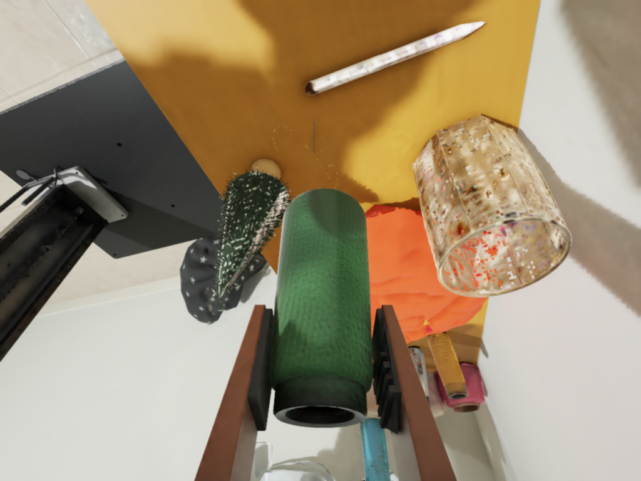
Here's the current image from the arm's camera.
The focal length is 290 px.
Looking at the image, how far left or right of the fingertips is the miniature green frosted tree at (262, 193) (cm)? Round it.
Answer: 5 left
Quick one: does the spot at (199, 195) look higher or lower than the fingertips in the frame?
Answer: higher
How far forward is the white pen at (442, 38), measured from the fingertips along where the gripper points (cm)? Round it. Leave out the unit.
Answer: 17
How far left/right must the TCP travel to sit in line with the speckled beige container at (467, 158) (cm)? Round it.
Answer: 11 right
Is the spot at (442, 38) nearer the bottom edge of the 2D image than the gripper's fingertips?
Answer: no
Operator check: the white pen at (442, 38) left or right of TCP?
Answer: right
